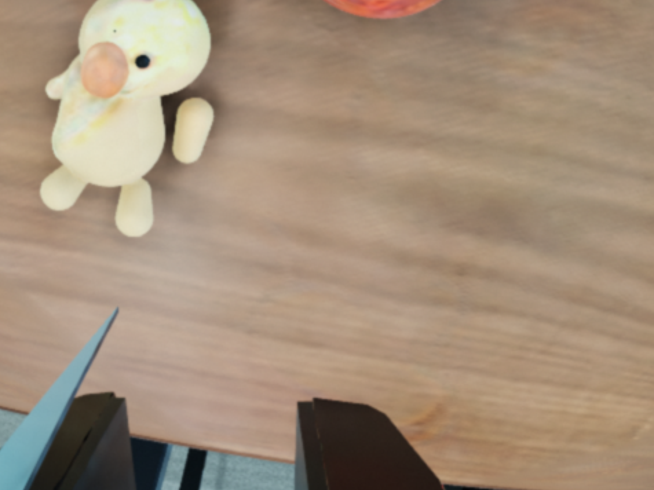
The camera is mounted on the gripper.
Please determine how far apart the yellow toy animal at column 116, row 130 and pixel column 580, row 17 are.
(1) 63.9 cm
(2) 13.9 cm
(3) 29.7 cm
2

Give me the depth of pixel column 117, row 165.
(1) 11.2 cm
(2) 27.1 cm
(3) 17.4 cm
3

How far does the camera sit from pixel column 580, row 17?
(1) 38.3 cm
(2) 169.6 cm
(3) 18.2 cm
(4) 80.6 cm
3

